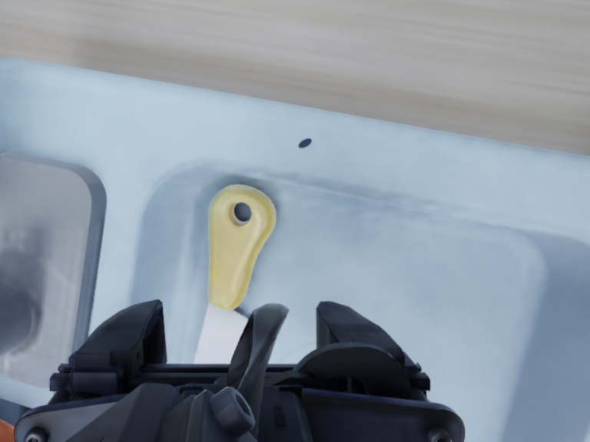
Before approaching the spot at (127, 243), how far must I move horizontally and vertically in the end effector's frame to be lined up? Left by 4.3 centimeters / up by 2.8 centimeters.
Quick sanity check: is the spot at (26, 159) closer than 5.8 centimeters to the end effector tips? Nope.
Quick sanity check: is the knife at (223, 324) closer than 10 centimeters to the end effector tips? Yep.
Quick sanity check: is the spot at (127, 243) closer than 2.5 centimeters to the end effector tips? Nope.
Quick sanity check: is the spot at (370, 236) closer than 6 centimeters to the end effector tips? Nope.
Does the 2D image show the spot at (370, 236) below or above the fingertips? Above.
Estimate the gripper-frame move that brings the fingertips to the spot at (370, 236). Right by 5.9 centimeters / up by 2.5 centimeters / forward by 5.2 centimeters.
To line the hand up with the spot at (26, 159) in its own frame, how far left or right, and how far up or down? Left by 7.9 centimeters / up by 6.0 centimeters.
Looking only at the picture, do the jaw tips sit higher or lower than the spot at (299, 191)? Lower.
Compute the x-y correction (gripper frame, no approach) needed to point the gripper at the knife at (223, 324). Left by 0.8 centimeters / down by 1.9 centimeters.
